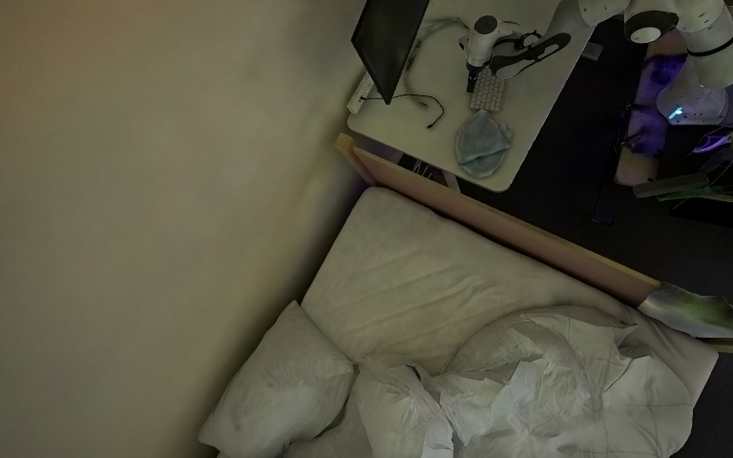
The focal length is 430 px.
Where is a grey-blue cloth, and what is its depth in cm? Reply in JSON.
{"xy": [476, 148], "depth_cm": 161.5}
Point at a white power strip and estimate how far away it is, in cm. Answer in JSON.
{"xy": [364, 91], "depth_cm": 177.8}
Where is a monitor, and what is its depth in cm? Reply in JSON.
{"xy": [388, 48], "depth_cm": 144.6}
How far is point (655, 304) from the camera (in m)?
1.42
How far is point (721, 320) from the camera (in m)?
1.25
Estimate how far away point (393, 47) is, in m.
1.48
